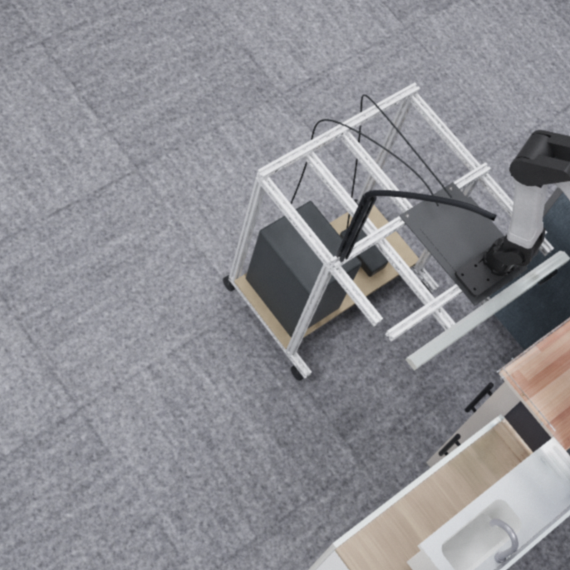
### Give me the range from the camera to the spot at (133,162). Give it in cm.
approximately 297 centimetres

### How far does the camera sit from the spot at (467,566) in cm?
approximately 212 centimetres

### So which is further, the spot at (565,358) or the spot at (135,312)?
the spot at (135,312)

### Say the depth of the spot at (547,149). Give it in cm.
approximately 196 centimetres

### Is it more than 600 centimetres from the camera to the spot at (537,74)? Answer yes or no.
no

### Could you estimate how far the spot at (216,164) is from the camera in cm?
approximately 301 centimetres

### Checking: how far is the spot at (565,358) from the spot at (216,164) in cm?
approximately 120 centimetres

